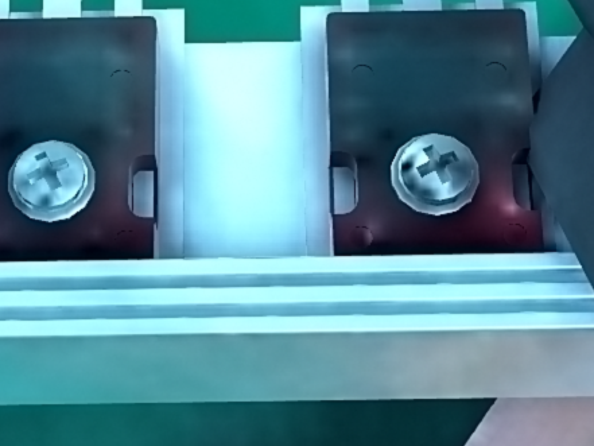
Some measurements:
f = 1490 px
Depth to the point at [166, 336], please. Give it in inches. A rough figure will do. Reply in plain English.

Looking through the camera, the point at [166, 336] is about 4 inches away.

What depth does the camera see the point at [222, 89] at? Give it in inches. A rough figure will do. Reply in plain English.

Seen from the camera, the point at [222, 89] lies at a depth of 5 inches.

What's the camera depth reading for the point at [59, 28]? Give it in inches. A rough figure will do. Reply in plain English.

The camera sees the point at [59, 28] at a depth of 5 inches.

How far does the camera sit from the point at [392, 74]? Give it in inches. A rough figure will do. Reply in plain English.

The point at [392, 74] has a depth from the camera of 5 inches.

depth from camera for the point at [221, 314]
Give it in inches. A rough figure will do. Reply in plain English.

Relative to the camera, the point at [221, 314] sits at a depth of 4 inches.

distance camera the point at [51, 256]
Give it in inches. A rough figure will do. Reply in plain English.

The point at [51, 256] appears at a camera distance of 4 inches.

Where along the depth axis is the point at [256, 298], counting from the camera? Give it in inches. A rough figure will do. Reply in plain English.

The point at [256, 298] lies at roughly 4 inches from the camera.

